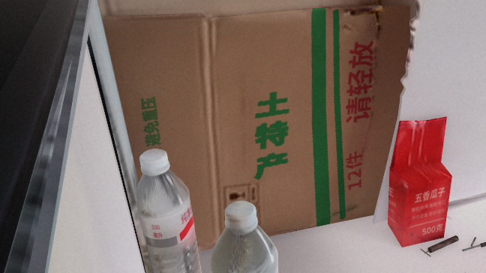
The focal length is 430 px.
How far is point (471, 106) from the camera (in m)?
0.655
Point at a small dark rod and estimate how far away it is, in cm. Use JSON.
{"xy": [432, 250], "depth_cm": 66.7}
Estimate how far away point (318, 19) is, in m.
0.566
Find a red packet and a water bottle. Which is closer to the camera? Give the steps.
Red packet: at (432, 184), depth ≈ 63.1 cm
Water bottle: at (178, 257), depth ≈ 54.7 cm
Compare the depths: 54.7 < 63.1
Closer: water bottle
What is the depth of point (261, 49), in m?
0.559
